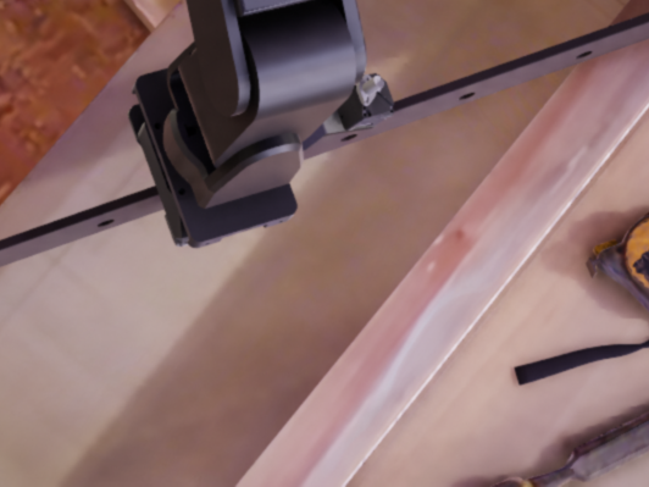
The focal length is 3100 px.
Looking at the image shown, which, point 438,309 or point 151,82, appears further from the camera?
point 438,309

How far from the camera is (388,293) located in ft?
6.381

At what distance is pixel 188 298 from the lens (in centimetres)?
193.8

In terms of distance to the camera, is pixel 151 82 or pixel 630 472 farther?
pixel 630 472

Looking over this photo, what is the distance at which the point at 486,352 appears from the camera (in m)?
1.907

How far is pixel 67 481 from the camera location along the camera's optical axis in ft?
6.270

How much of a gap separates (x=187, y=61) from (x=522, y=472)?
1.269 ft

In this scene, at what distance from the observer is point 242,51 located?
158.7cm

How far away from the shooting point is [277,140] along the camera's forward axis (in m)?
1.648

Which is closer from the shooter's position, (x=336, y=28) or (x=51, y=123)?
(x=336, y=28)

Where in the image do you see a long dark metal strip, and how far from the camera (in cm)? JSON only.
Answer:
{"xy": [432, 100], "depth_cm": 185.1}

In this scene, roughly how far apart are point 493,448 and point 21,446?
11.45 inches

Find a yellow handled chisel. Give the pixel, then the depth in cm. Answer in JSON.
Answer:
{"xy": [630, 438], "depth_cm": 188.8}

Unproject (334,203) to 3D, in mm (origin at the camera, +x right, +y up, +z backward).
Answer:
(7, 25, -1955)

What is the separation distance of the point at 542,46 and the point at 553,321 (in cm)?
18.7

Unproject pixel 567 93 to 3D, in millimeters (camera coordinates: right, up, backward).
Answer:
(149, 92, -1902)

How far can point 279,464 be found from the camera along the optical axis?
184.6 cm

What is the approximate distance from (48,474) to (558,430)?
31.5cm

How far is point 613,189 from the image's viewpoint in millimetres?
1932
